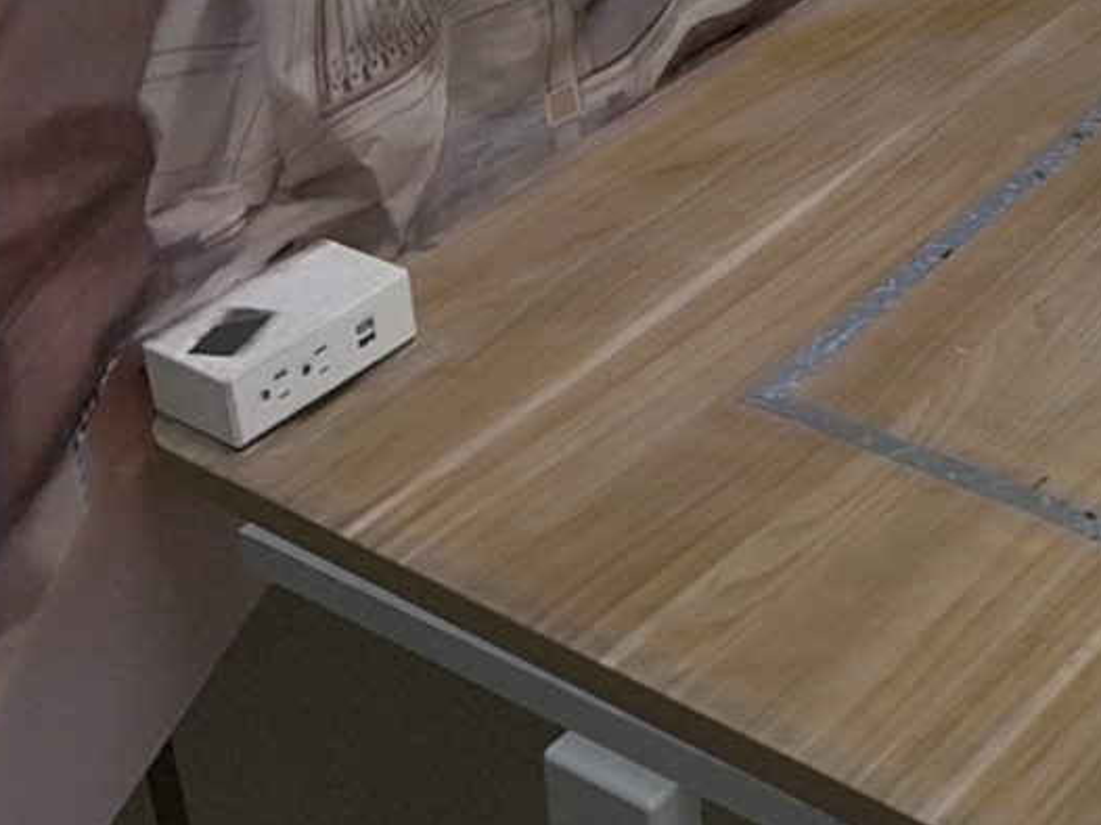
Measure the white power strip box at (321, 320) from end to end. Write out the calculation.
True size ≈ 15.6 cm
Opposite edges: (165, 413), (407, 271)
Apparent size = √((407 - 165)² + (413 - 271)²) = 281 px
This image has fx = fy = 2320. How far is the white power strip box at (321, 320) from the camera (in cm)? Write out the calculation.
Depth = focal length · true size / apparent size = 2320 · 15.6 / 281 = 128.8 cm
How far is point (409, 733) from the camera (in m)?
2.336
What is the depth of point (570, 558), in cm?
115.1
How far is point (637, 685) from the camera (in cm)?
107.1
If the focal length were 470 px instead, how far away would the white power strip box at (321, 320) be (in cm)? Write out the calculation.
Depth = focal length · true size / apparent size = 470 · 15.6 / 281 = 26.1 cm
